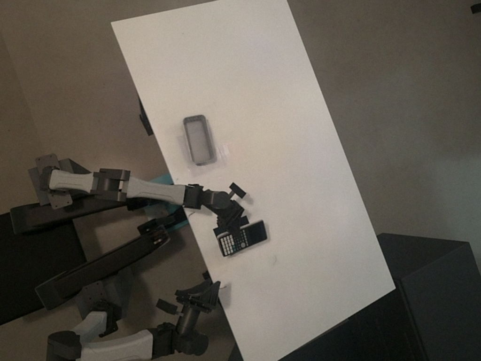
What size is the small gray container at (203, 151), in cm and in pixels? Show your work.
Actual size: about 18.8 cm
Edge pixels: (192, 115), (203, 162)
Apparent size = sqrt((203 - 192)^2 + (162 - 115)^2) = 48 px
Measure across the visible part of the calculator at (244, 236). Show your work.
Actual size: about 18.6 cm
Edge pixels: (219, 246), (265, 229)
Apparent size = sqrt((265 - 219)^2 + (246 - 229)^2) = 49 px
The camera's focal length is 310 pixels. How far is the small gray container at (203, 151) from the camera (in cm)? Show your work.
Distance from the camera = focal length * actual size / apparent size = 310 * 18.8 / 48 = 121.4 cm
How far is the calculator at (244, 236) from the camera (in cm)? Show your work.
Distance from the camera = focal length * actual size / apparent size = 310 * 18.6 / 49 = 117.7 cm
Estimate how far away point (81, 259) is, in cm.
139.4
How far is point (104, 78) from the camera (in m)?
1.911
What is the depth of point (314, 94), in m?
1.444
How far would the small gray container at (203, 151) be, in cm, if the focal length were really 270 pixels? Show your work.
Distance from the camera = focal length * actual size / apparent size = 270 * 18.8 / 48 = 105.8 cm
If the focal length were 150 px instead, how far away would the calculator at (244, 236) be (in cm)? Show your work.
Distance from the camera = focal length * actual size / apparent size = 150 * 18.6 / 49 = 56.9 cm
